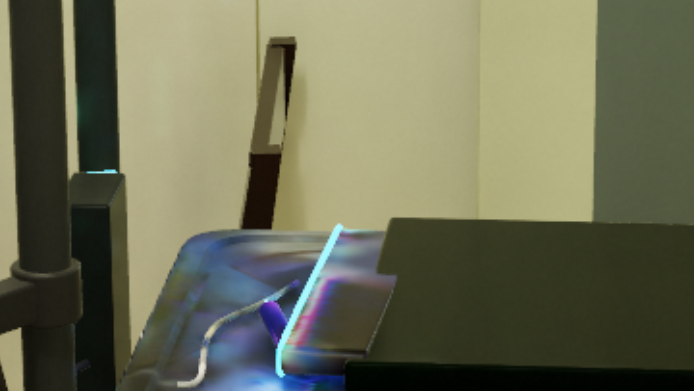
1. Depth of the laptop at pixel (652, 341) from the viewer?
About 7.8 ft
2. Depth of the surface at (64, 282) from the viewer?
About 7.2 ft
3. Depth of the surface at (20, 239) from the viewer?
About 7.2 ft
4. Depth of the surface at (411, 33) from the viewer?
About 12.1 ft
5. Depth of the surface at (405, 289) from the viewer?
About 8.1 ft
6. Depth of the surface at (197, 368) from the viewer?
About 7.9 ft
